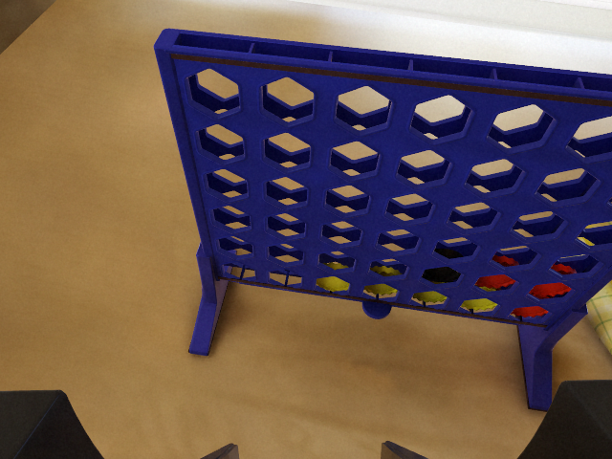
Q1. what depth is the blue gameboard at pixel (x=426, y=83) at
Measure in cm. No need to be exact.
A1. Approximately 20 cm.

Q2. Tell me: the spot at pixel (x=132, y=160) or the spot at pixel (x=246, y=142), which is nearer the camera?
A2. The spot at pixel (x=246, y=142).

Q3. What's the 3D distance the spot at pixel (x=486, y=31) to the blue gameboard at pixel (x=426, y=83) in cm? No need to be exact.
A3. Approximately 56 cm.

